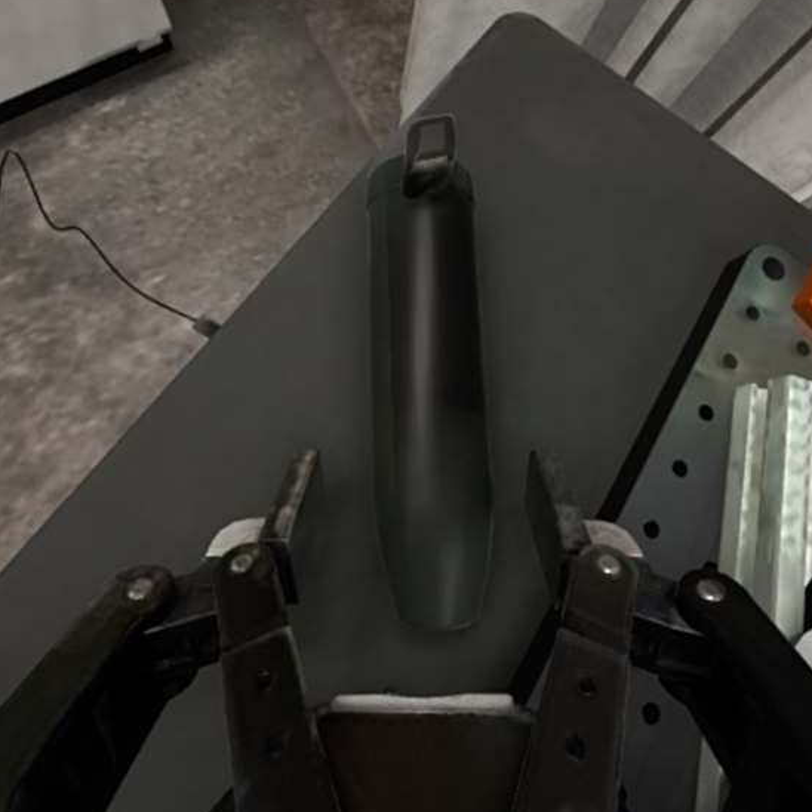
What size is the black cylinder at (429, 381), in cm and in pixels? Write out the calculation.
True size ≈ 14.8 cm
Opposite edges: (423, 118), (436, 631)
Size in pixels = √((436 − 423)² + (631 − 118)²) = 513 px
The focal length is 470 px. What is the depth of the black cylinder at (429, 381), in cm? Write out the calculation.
Depth = focal length × true size / size in pixels = 470 × 14.8 / 513 = 13.6 cm
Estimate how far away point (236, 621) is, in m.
0.09
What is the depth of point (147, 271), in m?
0.96
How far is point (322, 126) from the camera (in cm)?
109.5
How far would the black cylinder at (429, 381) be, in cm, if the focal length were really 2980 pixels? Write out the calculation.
Depth = focal length × true size / size in pixels = 2980 × 14.8 / 513 = 86.0 cm
